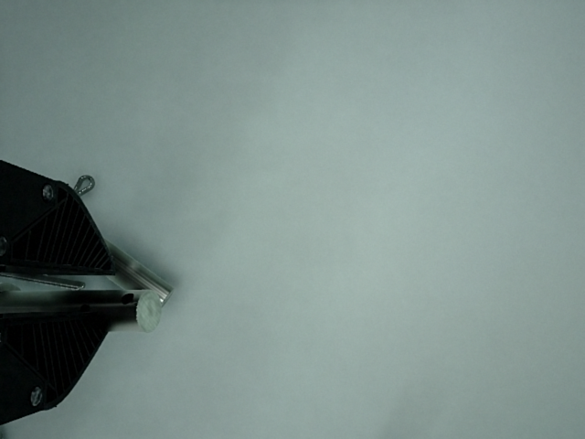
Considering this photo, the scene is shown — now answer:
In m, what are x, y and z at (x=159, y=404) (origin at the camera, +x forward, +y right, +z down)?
(0.254, -0.059, 0.083)

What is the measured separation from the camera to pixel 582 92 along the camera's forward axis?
0.966 feet

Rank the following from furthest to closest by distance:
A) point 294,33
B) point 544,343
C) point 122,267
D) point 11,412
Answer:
point 294,33, point 544,343, point 122,267, point 11,412

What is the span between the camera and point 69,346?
16.1cm

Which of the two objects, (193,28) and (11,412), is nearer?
(11,412)

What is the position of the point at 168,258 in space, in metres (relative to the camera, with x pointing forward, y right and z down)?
(0.266, -0.058, 0.018)

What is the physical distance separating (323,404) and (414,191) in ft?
0.36

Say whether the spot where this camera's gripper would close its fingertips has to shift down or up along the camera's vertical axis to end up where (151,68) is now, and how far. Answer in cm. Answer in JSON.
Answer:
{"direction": "up", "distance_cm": 10.6}

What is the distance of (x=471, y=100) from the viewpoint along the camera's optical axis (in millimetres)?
290

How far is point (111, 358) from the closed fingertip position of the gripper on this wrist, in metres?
0.07

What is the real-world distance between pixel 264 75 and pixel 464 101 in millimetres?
102

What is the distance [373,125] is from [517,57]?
3.39 inches

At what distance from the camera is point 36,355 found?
145 mm

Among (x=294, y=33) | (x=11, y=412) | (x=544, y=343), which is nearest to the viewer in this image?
(x=11, y=412)

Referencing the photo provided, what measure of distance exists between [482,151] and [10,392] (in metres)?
0.23

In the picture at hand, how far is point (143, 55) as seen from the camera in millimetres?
283

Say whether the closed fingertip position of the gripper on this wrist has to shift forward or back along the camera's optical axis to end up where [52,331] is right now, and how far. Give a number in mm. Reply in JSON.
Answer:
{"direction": "back", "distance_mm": 40}

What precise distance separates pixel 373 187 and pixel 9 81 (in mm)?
184

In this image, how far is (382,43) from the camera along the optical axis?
292mm

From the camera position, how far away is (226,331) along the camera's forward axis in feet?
0.86

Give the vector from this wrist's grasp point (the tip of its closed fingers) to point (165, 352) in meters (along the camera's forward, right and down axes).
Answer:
(0.066, 0.015, 0.030)

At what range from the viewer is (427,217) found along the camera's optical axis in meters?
0.28

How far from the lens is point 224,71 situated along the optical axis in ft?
0.93

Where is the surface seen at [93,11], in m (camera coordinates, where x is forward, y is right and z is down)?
(0.286, -0.100, -0.104)

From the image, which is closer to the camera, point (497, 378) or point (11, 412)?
point (11, 412)

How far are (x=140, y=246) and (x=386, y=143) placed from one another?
5.08 inches
